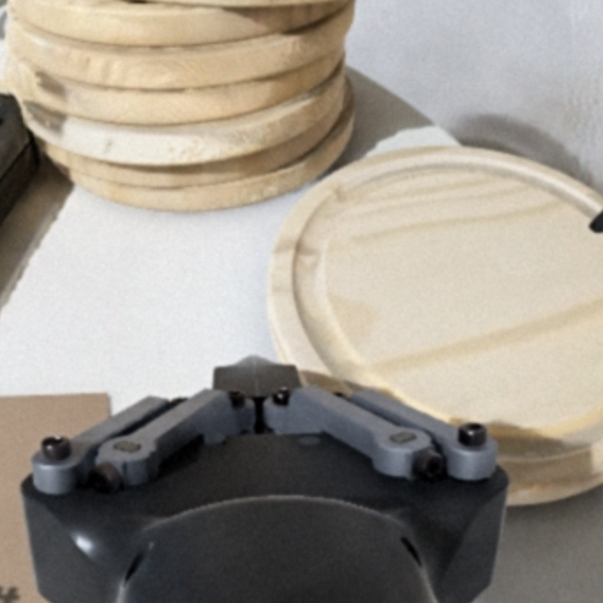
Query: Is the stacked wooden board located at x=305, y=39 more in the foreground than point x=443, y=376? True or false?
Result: False.
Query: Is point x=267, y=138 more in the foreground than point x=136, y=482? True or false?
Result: False.
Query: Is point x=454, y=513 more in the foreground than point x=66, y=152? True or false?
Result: True.
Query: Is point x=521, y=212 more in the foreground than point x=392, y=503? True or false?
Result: False.
